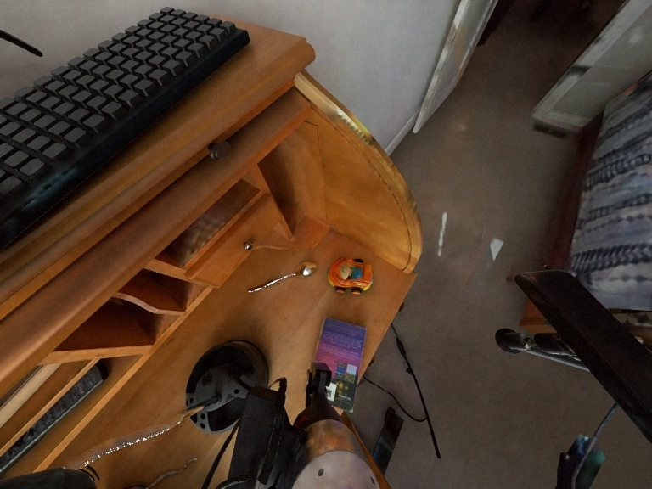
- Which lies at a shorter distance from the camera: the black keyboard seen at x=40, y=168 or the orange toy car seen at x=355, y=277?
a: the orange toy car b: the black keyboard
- b
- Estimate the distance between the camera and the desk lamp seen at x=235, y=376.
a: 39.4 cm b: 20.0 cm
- a
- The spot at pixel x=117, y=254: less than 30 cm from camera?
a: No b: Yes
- b
